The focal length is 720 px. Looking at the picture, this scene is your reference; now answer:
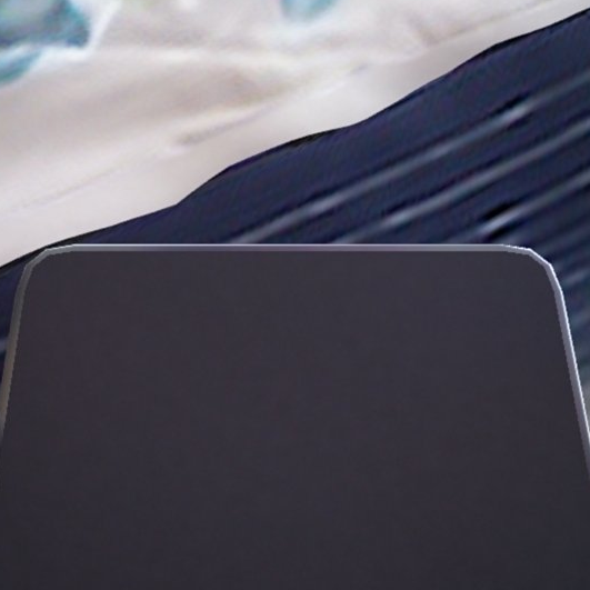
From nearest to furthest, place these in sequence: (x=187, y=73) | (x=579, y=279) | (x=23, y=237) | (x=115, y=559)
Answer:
(x=115, y=559) < (x=579, y=279) < (x=23, y=237) < (x=187, y=73)

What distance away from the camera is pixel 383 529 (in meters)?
0.10

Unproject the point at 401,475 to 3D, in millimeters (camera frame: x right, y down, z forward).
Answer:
(15, 25, 102)

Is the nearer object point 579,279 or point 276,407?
point 276,407

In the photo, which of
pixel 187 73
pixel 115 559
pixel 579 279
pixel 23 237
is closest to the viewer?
pixel 115 559

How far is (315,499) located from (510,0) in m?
0.27

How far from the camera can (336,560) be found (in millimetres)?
97

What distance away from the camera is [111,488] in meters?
0.10

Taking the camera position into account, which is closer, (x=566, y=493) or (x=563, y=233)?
(x=566, y=493)

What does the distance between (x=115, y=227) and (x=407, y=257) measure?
0.515 ft

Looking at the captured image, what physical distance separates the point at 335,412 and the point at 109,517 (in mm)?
35

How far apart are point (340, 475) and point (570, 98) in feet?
0.69

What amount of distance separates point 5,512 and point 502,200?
0.20 m

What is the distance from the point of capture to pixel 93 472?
0.10 metres

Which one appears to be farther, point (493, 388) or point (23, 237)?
point (23, 237)

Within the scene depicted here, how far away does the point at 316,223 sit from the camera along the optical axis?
248 millimetres

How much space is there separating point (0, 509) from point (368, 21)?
275 mm

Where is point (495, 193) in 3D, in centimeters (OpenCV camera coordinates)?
(7.0, -3.6, 25.5)

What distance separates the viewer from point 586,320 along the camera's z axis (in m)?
0.24

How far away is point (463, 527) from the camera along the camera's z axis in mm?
99

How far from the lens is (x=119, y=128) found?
30.0cm

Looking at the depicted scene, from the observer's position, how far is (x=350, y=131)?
25.3cm

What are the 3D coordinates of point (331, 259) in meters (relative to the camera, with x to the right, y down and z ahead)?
(0.006, -0.006, 0.116)
